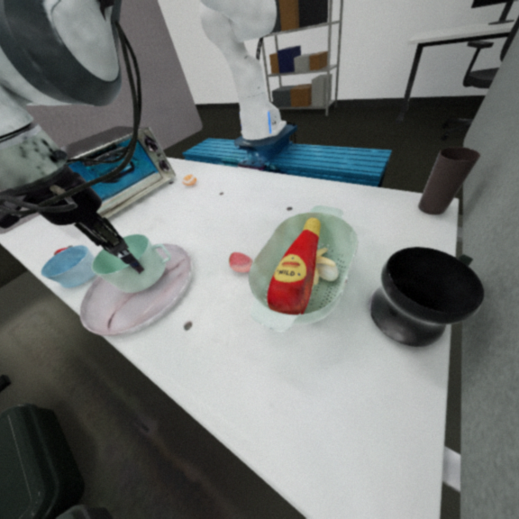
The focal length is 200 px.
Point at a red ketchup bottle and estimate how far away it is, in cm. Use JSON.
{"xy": [294, 294], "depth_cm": 34.1}
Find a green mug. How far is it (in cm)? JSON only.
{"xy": [113, 268], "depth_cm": 50.7}
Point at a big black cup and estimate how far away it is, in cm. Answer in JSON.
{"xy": [405, 298], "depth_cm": 28.0}
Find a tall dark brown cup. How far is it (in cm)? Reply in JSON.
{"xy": [458, 166], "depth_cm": 45.3}
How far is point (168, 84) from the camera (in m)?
1.16
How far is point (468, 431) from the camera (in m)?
0.26
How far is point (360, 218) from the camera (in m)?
0.59
